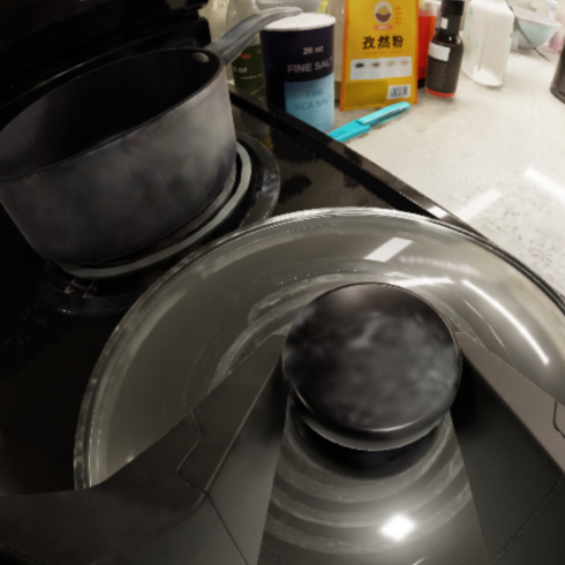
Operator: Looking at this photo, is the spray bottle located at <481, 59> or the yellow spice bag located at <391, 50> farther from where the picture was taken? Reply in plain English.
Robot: That would be the spray bottle.
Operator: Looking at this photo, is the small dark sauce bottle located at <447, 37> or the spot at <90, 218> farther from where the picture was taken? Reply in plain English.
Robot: That would be the small dark sauce bottle located at <447, 37>.
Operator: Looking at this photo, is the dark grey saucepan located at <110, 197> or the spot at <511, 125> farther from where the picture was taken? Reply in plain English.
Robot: That would be the spot at <511, 125>.
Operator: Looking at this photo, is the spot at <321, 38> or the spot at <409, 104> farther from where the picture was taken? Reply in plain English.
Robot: That would be the spot at <409, 104>.
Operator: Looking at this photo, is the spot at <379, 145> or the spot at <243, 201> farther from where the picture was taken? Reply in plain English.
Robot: That would be the spot at <379, 145>.
